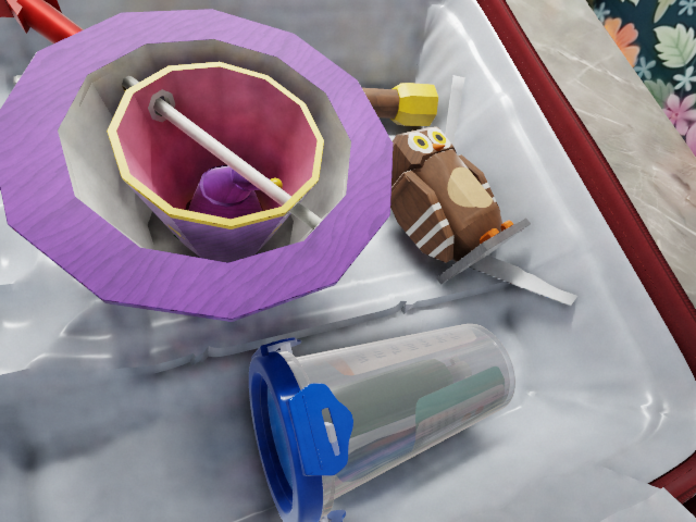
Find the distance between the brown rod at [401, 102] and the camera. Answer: In camera coordinates, the brown rod at [401, 102] has a depth of 34.5 cm.
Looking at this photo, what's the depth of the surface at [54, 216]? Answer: In this image, the depth of the surface at [54, 216] is roughly 14.5 cm.
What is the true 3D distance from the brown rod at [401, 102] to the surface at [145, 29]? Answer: The direct distance between the brown rod at [401, 102] and the surface at [145, 29] works out to 21.4 cm.
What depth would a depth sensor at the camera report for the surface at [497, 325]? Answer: Measured from the camera, the surface at [497, 325] is 31.1 cm away.
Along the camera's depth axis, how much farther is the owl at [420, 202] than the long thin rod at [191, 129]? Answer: Subtracting the depth of the long thin rod at [191, 129] from that of the owl at [420, 202] gives 8.4 cm.
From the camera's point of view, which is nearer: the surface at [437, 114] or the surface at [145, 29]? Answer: Of the surface at [437, 114] and the surface at [145, 29], the lower depth value goes to the surface at [145, 29].
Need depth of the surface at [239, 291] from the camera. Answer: Relative to the camera, the surface at [239, 291] sits at a depth of 15.2 cm.
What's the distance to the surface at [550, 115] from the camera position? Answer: In this image, the depth of the surface at [550, 115] is roughly 29.6 cm.
